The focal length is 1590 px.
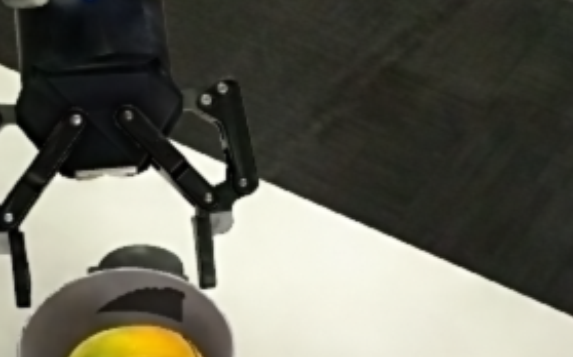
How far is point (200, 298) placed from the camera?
88.2 cm

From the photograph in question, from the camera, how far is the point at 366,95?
8.934 feet

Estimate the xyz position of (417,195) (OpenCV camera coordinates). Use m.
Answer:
(0.211, 0.028, 2.557)

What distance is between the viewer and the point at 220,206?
31.25 inches

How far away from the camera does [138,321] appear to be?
3.012 ft

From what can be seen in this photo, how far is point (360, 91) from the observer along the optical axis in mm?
2730

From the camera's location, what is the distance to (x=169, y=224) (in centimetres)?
103.3

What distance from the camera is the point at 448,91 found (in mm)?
2742

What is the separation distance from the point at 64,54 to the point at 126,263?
0.181m

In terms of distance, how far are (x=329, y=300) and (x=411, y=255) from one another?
0.222 ft

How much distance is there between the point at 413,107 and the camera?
270.7cm

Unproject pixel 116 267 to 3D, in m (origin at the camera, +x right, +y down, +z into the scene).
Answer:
(-0.096, 0.050, 0.893)

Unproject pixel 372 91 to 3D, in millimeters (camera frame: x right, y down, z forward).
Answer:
(147, -149, 2731)

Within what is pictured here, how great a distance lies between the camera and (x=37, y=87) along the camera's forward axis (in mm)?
780
